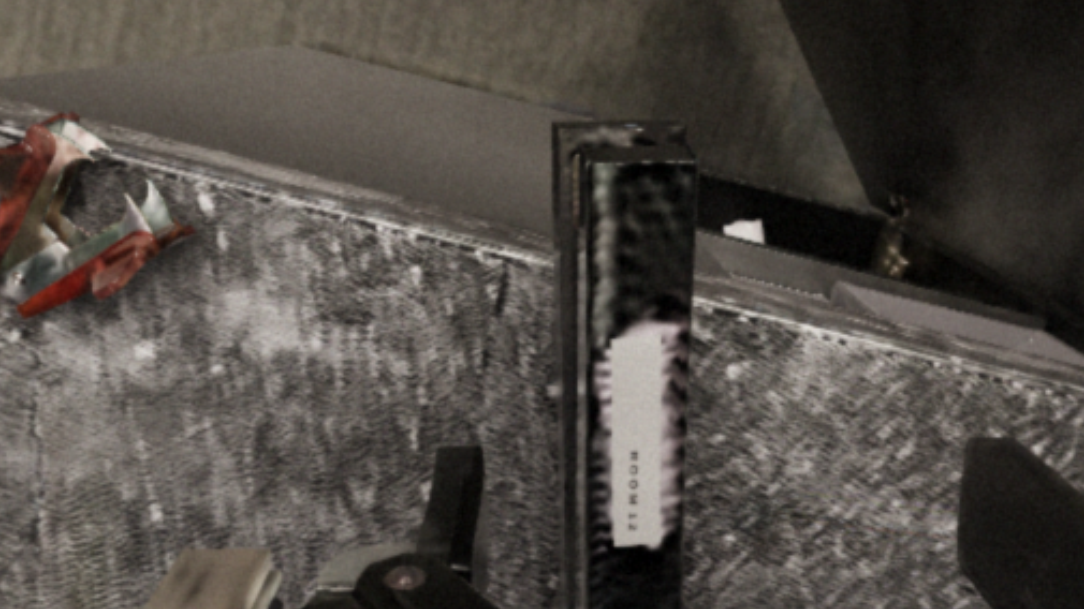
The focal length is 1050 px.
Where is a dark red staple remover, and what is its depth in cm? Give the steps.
Position in the image: (28, 213)
Edges: (7, 146), (115, 292)
Span in the image = sqrt((115 - 7)^2 + (292 - 146)^2) = 182 px
Physical span ≈ 4.5 cm
Depth = focal length * physical span / span in the image = 1050 * 4.5 / 182 = 26.0 cm
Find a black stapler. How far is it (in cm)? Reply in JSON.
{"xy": [645, 206], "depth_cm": 24.0}
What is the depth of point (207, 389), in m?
0.307
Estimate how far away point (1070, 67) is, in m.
0.531
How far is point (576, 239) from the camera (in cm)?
28.7
